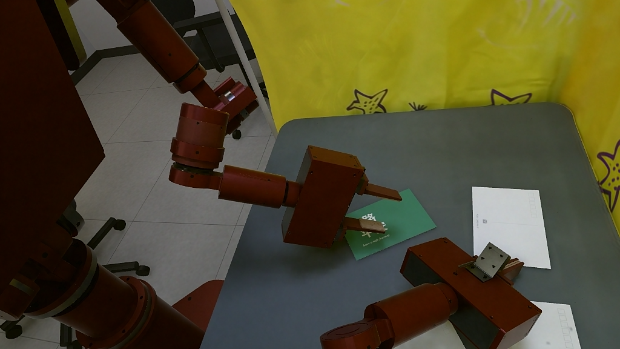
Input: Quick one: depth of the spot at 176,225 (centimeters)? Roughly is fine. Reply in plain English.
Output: The distance between the lens and the spot at 176,225 is 177 cm.
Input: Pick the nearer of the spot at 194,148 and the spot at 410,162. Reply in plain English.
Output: Of the two, the spot at 194,148 and the spot at 410,162, the one nearest the camera is the spot at 194,148.
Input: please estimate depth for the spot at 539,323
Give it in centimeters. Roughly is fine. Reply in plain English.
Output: As far as I can tell, the spot at 539,323 is 47 cm from the camera.
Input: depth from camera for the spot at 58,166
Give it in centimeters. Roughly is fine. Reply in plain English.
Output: Along the camera's viewing axis, the spot at 58,166 is 44 cm out.
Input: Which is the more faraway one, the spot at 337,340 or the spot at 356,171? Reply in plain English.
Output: Measured from the camera, the farther of the spot at 337,340 and the spot at 356,171 is the spot at 356,171.
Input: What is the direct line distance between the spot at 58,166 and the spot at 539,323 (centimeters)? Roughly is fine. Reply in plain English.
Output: The real-world distance between the spot at 58,166 and the spot at 539,323 is approximately 64 cm.
